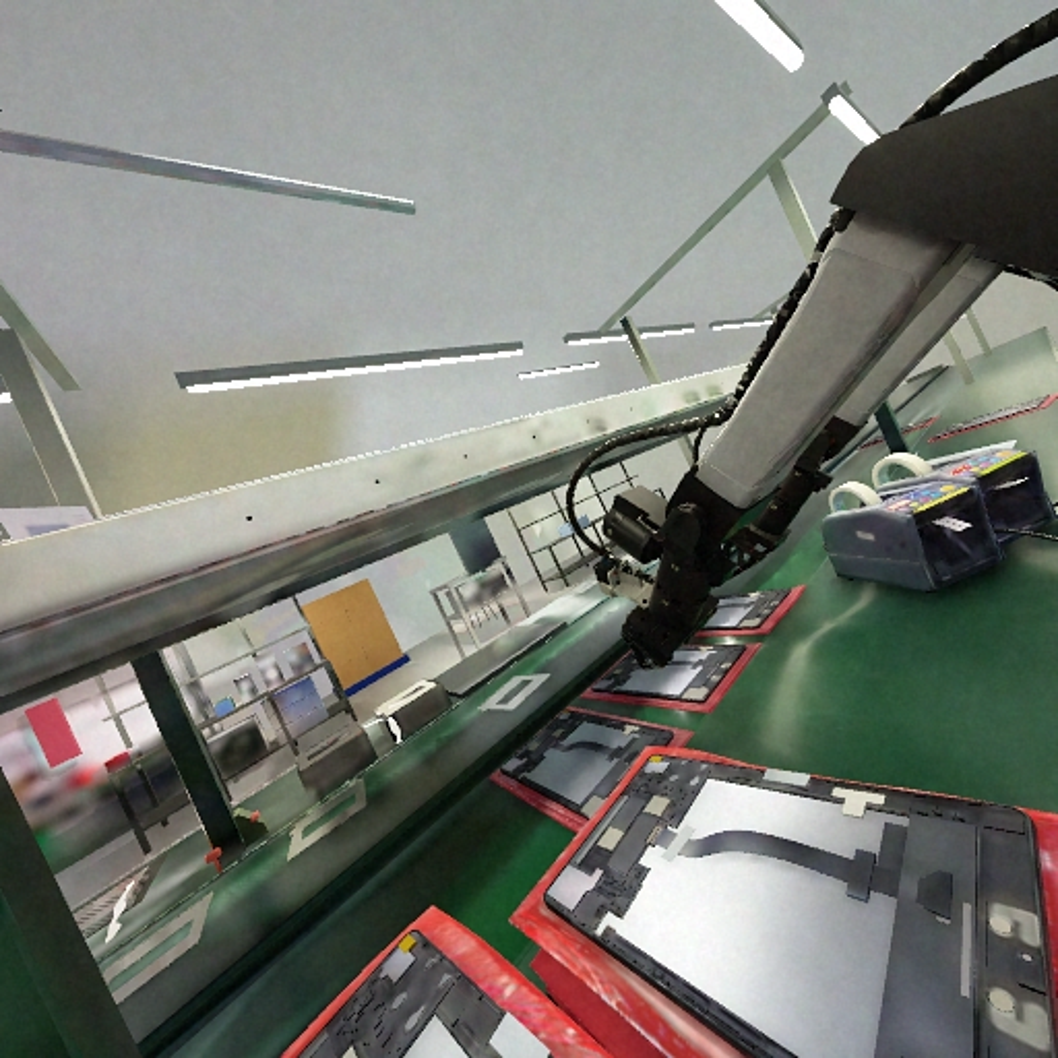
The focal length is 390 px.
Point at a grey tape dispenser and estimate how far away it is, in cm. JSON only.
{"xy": [908, 538], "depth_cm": 57.2}
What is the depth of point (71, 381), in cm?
90.5
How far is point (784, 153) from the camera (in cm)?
129.0
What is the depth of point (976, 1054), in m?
0.141
